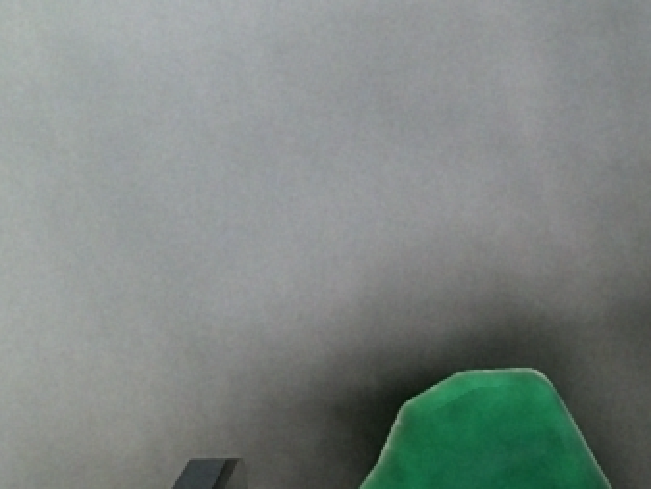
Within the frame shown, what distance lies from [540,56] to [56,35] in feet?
0.23

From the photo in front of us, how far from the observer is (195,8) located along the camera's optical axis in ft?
0.53

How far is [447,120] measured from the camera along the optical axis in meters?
0.16

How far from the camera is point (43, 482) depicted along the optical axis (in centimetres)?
17.9

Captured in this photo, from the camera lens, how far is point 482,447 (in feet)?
0.49

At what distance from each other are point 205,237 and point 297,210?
0.01 m

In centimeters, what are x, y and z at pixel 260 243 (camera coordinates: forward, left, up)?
(16.8, 1.0, 0.0)

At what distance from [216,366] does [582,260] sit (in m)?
0.06

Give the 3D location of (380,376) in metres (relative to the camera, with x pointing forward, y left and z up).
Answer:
(0.171, -0.008, -0.020)

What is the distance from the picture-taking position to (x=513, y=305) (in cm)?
16.7

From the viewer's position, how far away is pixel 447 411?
153mm

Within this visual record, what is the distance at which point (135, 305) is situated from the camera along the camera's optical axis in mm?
172

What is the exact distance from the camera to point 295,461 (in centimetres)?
17.4

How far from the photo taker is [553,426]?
0.15 m

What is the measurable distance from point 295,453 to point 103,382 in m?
0.03

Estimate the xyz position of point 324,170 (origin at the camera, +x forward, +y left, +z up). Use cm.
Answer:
(16.5, 0.0, 1.1)
